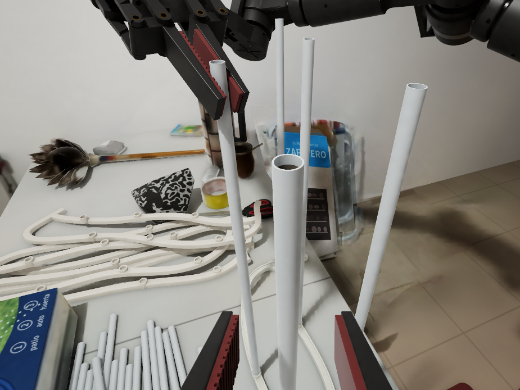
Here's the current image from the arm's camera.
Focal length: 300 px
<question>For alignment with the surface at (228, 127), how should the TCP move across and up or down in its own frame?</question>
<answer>46 mm left and 101 mm up</answer>
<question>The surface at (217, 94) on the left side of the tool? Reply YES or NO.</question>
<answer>YES</answer>
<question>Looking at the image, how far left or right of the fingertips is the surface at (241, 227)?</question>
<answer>46 mm left</answer>
